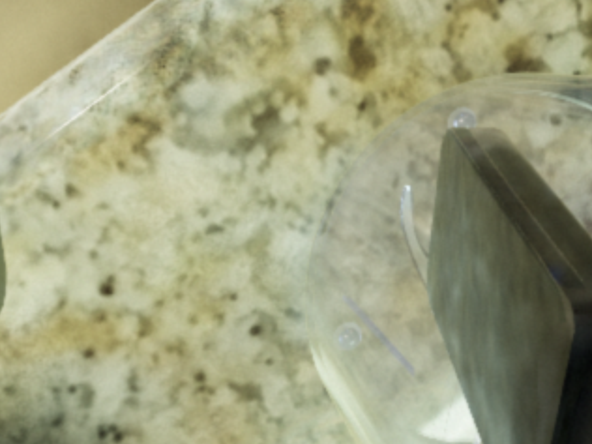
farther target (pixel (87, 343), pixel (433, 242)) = pixel (87, 343)
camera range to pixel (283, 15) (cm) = 20.8
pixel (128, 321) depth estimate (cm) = 21.9
